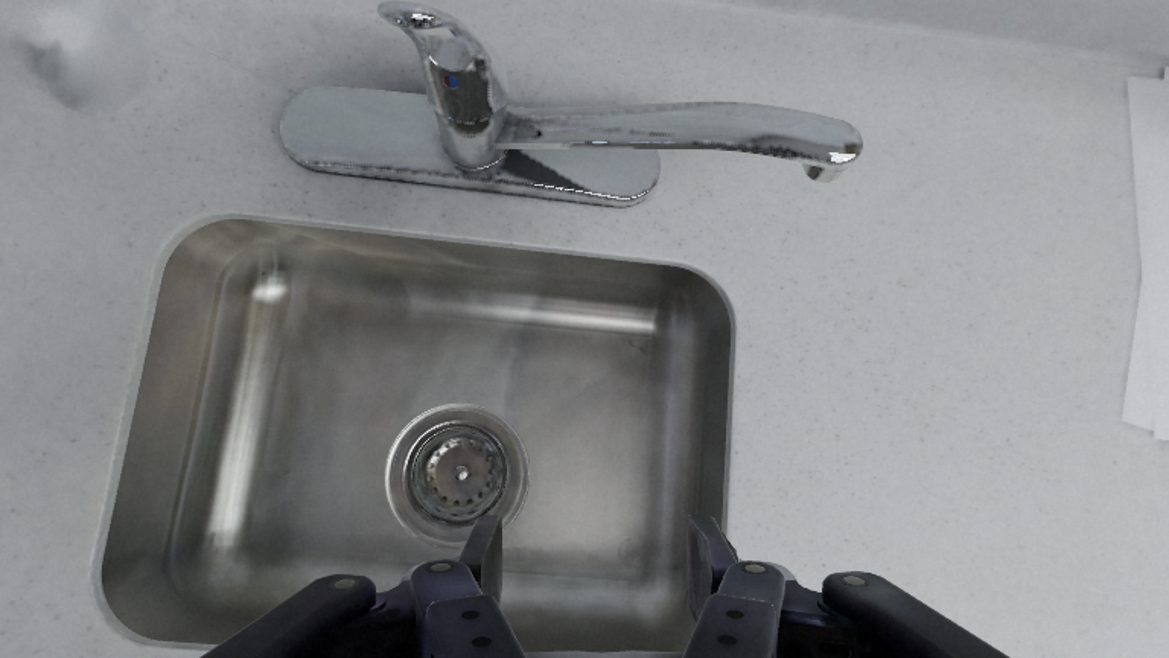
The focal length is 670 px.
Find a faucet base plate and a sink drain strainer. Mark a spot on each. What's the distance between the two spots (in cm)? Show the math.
Faucet base plate: at (323, 128), depth ≈ 44.0 cm
Sink drain strainer: at (455, 468), depth ≈ 59.9 cm
Difference in the image plane ≈ 26.2 cm
Depth difference = 59.9 - 44.0 = 15.9 cm
Distance = sqrt(difference in the image plane^2 + depth difference^2) = sqrt(26.2^2 + 15.9^2) = 30.6 cm
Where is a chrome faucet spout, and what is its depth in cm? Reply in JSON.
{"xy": [582, 125], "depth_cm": 37.8}
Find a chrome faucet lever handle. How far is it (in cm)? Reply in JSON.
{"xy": [461, 69], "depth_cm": 34.7}
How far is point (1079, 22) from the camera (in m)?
0.482
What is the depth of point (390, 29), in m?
0.470
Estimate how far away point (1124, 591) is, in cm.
44.4
